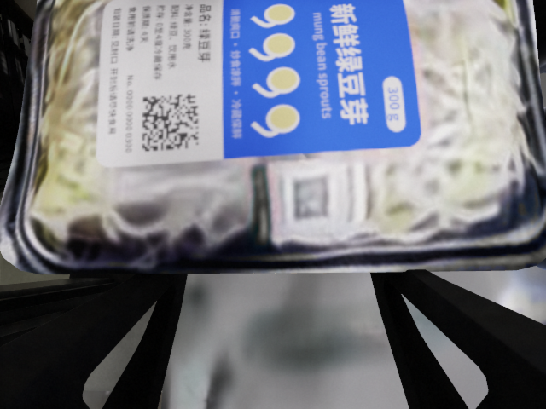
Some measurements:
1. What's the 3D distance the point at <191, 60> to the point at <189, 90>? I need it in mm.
10 millimetres.
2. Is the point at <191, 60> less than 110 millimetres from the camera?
Yep.
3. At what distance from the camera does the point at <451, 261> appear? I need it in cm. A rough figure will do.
9 centimetres.
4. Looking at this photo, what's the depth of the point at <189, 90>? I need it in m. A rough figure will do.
0.08 metres.
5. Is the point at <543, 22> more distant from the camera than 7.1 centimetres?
Yep.
